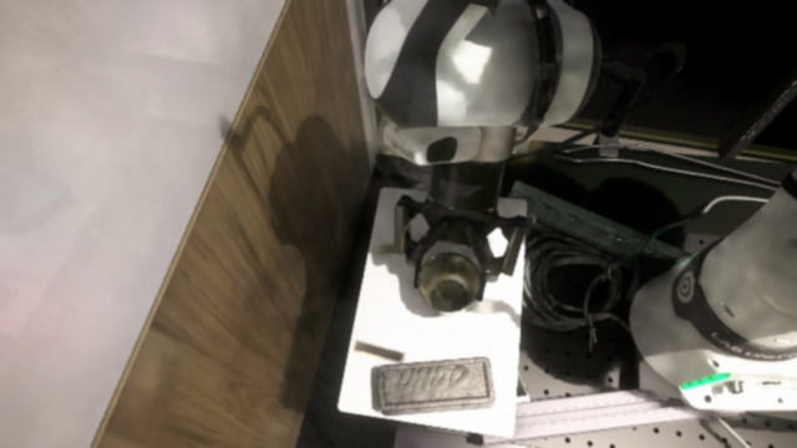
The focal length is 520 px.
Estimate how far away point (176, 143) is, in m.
0.554
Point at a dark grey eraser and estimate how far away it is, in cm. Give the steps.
Position in the image: (470, 392)
Edges: (378, 391), (492, 381)
Span in the image = √((492 - 378)² + (391 - 381)²) = 114 px
True span ≈ 12.6 cm
Distance from the camera = focal length · true span / span in the image = 520 · 12.6 / 114 = 57.5 cm
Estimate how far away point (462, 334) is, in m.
0.629
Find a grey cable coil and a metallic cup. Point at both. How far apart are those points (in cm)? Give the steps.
Grey cable coil: at (559, 316), depth ≈ 65.3 cm
Metallic cup: at (456, 290), depth ≈ 65.0 cm
Offset across the image ≈ 13.3 cm
Depth offset = 65.3 - 65.0 = 0.3 cm
Distance = √(offset across the image² + depth offset²) = √(13.3² + 0.3²) = 13.3 cm
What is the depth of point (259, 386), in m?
0.964
